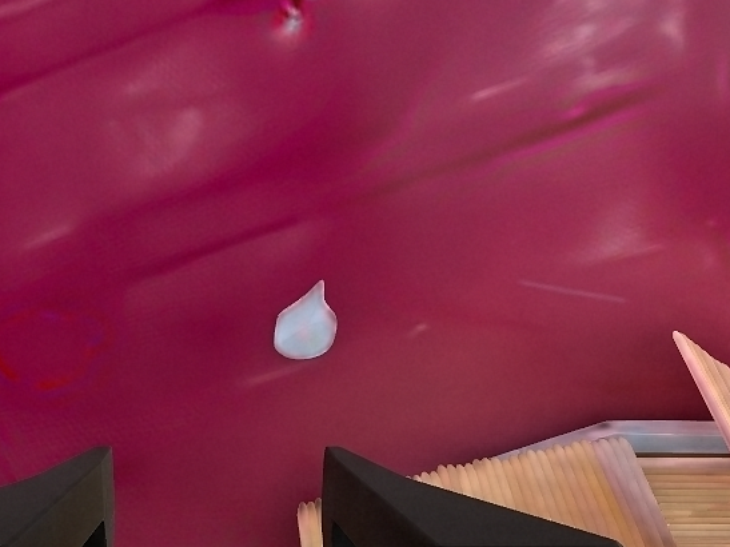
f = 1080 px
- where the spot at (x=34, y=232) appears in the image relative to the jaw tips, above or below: above
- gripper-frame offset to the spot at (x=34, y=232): 34 millimeters to the left, then 30 millimeters up, then 41 millimeters forward
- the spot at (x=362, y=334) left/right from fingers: 29 millimeters to the right
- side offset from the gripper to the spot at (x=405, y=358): 38 millimeters to the right
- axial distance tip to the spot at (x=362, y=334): 43 millimeters
